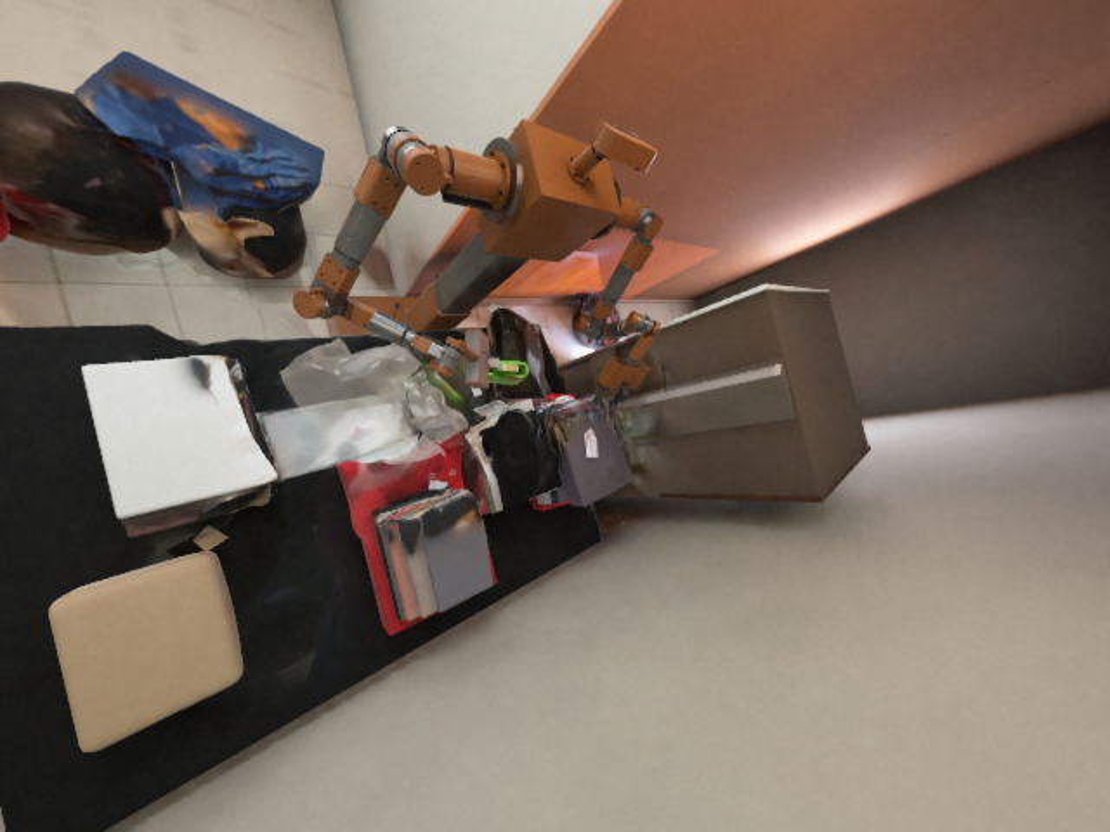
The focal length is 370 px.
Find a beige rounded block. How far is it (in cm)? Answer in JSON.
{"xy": [176, 638], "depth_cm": 77.7}
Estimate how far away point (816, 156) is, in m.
1.76
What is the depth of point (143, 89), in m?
1.33
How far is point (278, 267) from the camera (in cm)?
165.0
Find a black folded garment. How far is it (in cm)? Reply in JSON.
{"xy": [505, 444], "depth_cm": 117.9}
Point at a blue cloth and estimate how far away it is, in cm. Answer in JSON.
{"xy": [257, 163], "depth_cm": 146.0}
